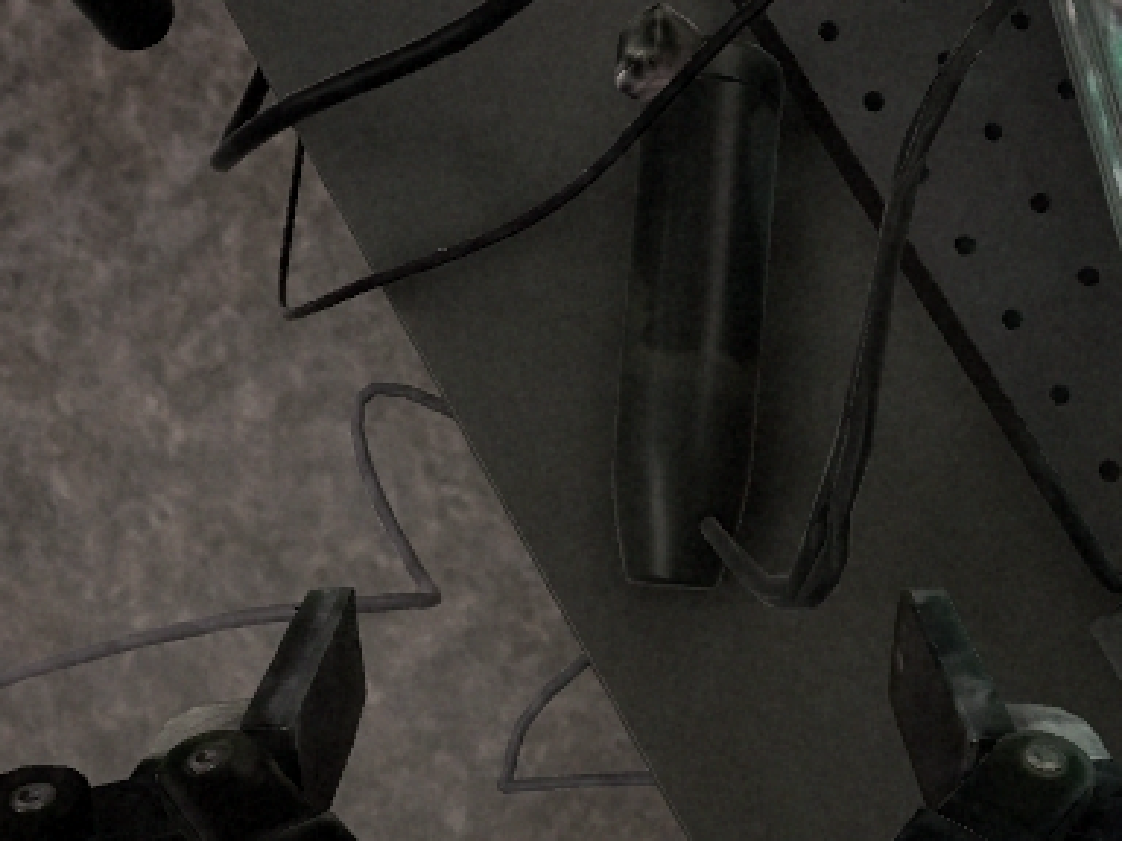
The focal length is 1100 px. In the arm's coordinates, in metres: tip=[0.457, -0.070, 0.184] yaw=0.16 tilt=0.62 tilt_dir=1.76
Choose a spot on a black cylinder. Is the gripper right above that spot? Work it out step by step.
Black cylinder: at (673, 474)
Spot straight below the gripper: (635, 623)
Error right in the image ≈ 0.010 m
Error up in the image ≈ 0.037 m
Image right, in the arm's axes = (cos(yaw), sin(yaw)) = (cos(0.16), sin(0.16)) = (0.987, 0.159)
Image up, in the arm's axes = (-sin(yaw), cos(yaw)) = (-0.159, 0.987)
Move = error right × image right + error up × image up = 0.010 × (0.987, 0.159) + 0.037 × (-0.159, 0.987) = (0.004, 0.038) m
Target = tip + move = (0.457, -0.070) + (0.004, 0.038) = (0.461, -0.032) m
Length of the move = √(0.004² + 0.038²) = 0.038 m
Lined up (within 0.02 m)? 0.038 ≥ 0.02, so no
